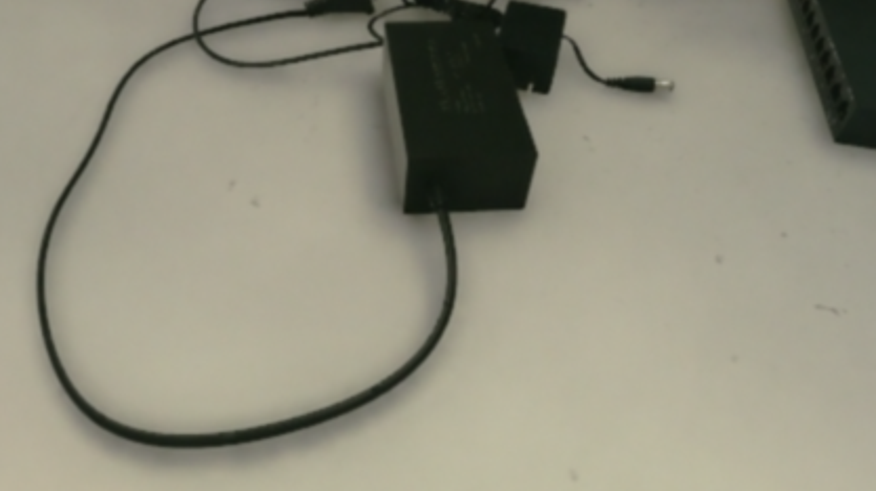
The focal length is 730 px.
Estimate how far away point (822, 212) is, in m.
0.351
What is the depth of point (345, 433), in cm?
26.2
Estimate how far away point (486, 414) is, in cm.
27.0
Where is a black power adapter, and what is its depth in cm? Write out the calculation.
Pixel: (435, 84)
Opposite edges: (388, 125), (520, 105)
Apparent size = √((520 − 388)² + (125 − 105)²) = 134 px
True size ≈ 6.5 cm
Distance = focal length × true size ÷ apparent size = 730 × 6.5 ÷ 134 = 35.4 cm
